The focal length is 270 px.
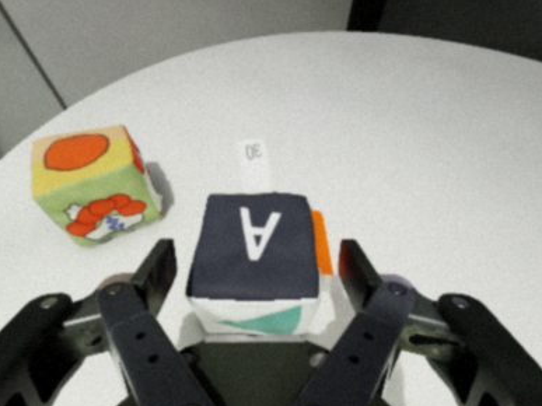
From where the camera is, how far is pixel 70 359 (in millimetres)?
89

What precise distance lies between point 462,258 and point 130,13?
896 millimetres

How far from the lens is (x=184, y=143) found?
1.134 ft

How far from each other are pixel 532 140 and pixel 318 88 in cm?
29.9

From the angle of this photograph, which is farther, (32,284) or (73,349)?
(32,284)

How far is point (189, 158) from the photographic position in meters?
0.328

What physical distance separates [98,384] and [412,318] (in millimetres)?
210

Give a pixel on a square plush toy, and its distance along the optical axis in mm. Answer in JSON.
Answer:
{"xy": [283, 240], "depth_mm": 166}

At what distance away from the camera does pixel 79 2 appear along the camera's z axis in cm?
63.5

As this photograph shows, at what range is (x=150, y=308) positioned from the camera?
0.107 meters

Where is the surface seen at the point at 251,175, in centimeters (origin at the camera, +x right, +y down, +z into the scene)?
(-1.5, -2.0, 19.2)

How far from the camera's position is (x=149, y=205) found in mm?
246

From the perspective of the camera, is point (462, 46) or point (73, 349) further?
point (462, 46)

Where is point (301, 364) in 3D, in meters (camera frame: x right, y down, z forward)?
(0.008, 0.043, 0.072)

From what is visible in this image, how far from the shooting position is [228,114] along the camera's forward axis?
1.276 feet

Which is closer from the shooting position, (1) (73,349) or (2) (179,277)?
(1) (73,349)

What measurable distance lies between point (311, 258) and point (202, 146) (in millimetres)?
242

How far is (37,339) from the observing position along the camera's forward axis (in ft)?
0.248
